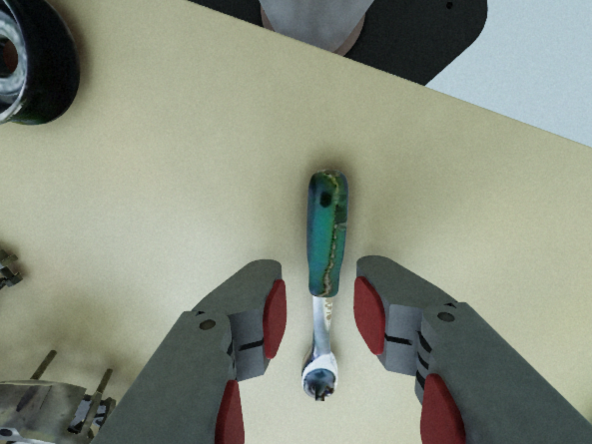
How far off is the green handled ratchet @ (324, 205) from whoever took this picture, in centimeters? Digits only. 16.1
How far off is the point at (487, 414) from whoever took this picture, in centimeters? Digits only. 8.0
How far off is the point at (498, 352) from whoever took this picture, in centimeters? Digits only. 10.0
How far off is the point at (194, 426) from whoever took this picture, in centimeters? Digits only. 8.1
